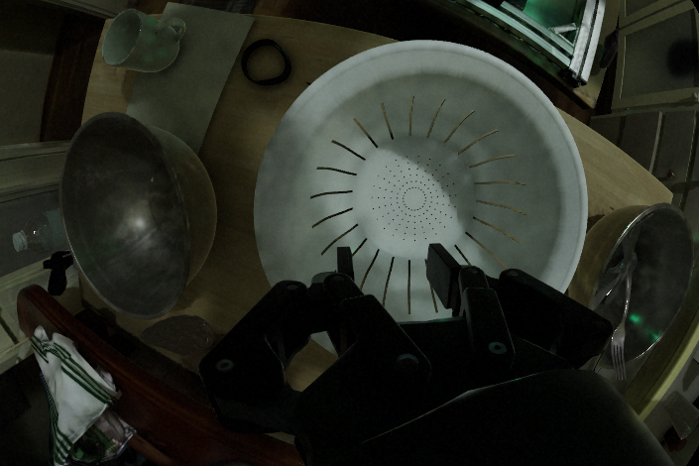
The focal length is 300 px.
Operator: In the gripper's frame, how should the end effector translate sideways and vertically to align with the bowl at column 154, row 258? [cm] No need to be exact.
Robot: Left by 31 cm, down by 11 cm.
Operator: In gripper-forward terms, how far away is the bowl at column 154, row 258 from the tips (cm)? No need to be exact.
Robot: 22 cm.
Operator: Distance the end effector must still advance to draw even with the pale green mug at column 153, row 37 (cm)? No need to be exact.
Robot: 19 cm.
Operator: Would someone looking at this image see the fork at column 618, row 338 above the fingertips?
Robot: No.
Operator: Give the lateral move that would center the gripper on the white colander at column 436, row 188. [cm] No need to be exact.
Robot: Right by 9 cm.
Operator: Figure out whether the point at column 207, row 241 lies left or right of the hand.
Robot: Left.
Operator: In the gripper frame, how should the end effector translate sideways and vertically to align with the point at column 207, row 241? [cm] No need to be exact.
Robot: Left by 17 cm, down by 5 cm.
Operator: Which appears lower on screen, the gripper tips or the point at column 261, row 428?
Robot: The point at column 261, row 428.
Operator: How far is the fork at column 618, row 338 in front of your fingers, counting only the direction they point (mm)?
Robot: 39 mm.
